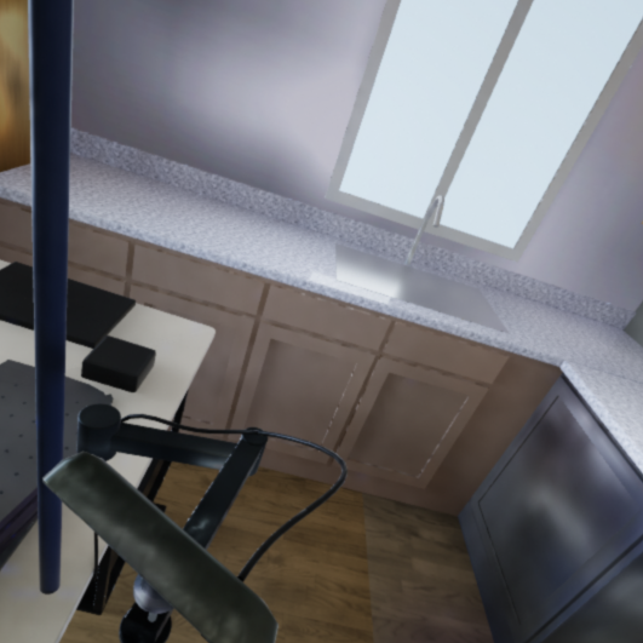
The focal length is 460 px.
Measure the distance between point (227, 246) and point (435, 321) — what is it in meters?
0.792

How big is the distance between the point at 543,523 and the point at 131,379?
1.464 meters

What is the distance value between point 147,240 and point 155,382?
2.318 feet

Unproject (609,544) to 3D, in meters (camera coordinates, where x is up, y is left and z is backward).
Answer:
(-0.646, -0.829, -1.293)

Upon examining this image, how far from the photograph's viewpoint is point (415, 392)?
1820 millimetres

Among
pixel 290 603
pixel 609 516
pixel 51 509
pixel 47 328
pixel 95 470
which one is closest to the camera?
pixel 95 470

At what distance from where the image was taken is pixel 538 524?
1.601m

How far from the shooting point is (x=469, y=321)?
1.773 metres

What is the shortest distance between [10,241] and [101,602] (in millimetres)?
1224

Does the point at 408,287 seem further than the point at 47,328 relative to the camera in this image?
Yes

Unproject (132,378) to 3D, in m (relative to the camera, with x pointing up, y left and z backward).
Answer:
(-0.123, 0.399, -0.949)

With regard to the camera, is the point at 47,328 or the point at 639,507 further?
the point at 639,507

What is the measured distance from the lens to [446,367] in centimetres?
175.3

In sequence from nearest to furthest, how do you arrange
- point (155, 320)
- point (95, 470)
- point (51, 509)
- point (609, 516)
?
point (95, 470)
point (51, 509)
point (155, 320)
point (609, 516)

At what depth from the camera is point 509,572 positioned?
1659mm

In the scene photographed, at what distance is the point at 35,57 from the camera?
306 mm

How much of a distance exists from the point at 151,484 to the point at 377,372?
90.5 cm

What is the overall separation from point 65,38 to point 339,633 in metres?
1.716

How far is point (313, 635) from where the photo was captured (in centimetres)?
143.7

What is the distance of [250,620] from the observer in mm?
229

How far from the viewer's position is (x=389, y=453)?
1.967 metres

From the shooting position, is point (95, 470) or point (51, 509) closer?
point (95, 470)

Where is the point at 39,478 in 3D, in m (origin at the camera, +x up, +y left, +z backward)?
(-0.172, 0.308, -0.477)
